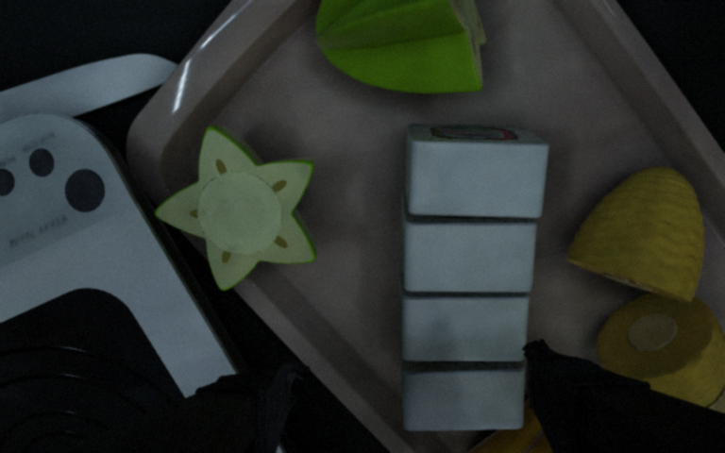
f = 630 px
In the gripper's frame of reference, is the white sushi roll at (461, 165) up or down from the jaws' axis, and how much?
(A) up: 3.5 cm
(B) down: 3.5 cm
A

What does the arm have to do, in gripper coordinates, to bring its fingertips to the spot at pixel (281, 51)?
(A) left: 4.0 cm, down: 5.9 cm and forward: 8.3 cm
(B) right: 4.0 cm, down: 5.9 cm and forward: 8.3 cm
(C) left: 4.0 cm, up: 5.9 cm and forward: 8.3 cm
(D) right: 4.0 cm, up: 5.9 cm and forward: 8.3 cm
C

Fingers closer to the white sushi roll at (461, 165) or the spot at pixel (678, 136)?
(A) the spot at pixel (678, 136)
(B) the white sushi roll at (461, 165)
B

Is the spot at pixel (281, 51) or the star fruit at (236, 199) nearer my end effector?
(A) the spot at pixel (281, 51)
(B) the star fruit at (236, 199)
B

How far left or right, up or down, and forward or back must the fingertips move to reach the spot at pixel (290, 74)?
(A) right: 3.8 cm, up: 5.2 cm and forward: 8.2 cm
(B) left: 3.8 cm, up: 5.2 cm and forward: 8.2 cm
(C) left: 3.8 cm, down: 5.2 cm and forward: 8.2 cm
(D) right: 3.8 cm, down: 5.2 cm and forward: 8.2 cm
B

